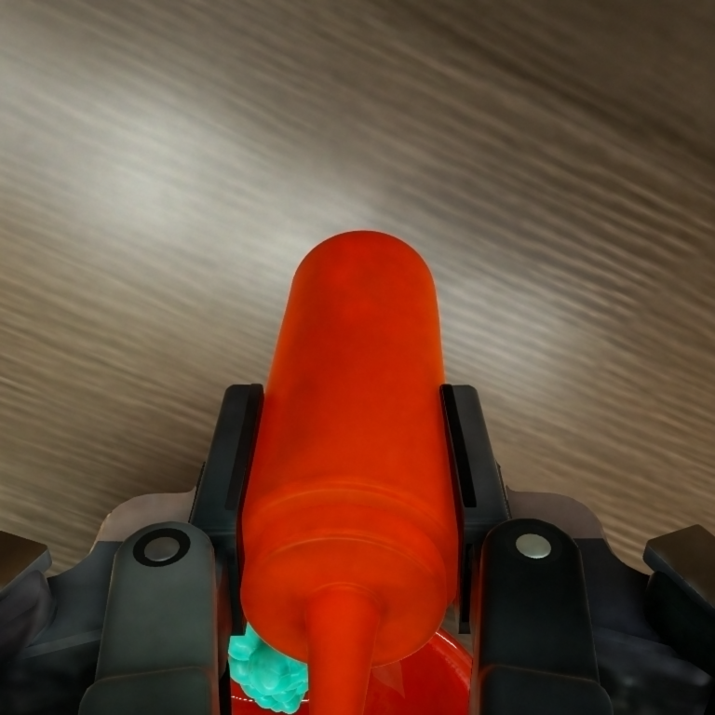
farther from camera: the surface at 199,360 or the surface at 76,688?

surface at 199,360

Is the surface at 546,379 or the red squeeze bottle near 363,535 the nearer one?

red squeeze bottle near 363,535

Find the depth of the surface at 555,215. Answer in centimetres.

20.7

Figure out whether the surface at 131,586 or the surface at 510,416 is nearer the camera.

surface at 131,586

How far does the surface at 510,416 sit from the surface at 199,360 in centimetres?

10.0

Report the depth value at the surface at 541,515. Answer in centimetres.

10.3

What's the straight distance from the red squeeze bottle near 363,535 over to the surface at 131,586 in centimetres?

2.9

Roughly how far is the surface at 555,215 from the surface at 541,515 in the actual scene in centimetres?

12.4

